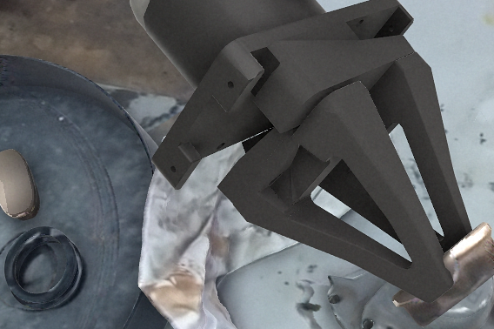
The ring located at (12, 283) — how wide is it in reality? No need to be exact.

5 centimeters.

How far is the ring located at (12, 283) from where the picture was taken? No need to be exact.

48 centimeters.

